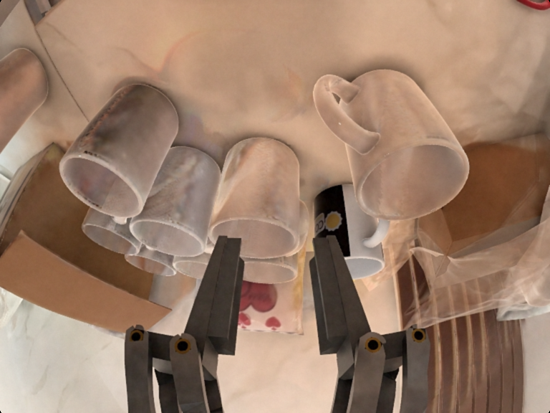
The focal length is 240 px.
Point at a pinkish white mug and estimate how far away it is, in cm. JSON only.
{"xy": [267, 220], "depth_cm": 17.1}
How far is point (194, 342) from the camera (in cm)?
6.8
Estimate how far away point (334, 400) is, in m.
0.07
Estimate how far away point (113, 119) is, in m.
0.14
